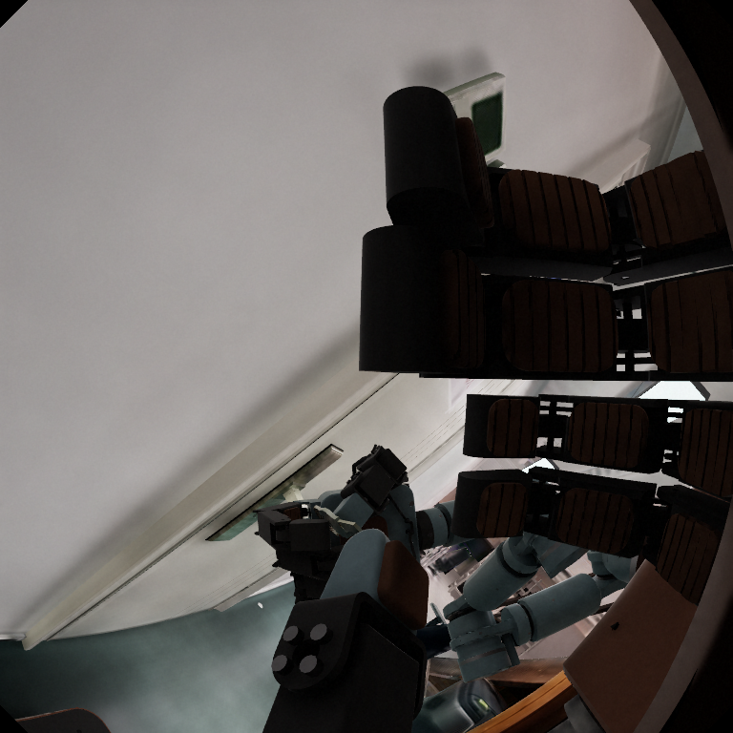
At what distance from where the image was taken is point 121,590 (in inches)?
20.55

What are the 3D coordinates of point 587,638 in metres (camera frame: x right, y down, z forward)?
(0.189, 0.233, 0.185)

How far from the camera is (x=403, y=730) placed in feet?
0.127

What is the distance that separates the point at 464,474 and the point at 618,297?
0.067 metres

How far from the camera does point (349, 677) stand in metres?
0.041

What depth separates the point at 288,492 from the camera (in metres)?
0.608

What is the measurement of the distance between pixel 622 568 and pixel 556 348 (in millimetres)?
502

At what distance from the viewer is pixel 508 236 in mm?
61

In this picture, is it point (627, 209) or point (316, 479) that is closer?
point (627, 209)

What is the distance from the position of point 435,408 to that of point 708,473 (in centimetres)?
84.6

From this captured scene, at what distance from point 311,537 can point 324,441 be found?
1.250ft

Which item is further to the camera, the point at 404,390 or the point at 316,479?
the point at 316,479

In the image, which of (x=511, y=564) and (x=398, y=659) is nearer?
(x=398, y=659)

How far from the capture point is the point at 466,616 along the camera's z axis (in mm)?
401

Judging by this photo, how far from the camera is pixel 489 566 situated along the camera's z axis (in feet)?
1.216

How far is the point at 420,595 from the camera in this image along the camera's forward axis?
0.070 m

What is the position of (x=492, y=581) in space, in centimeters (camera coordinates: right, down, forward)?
(16.0, 27.4, 35.9)

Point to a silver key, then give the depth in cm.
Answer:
[336, 523], 20.7 cm
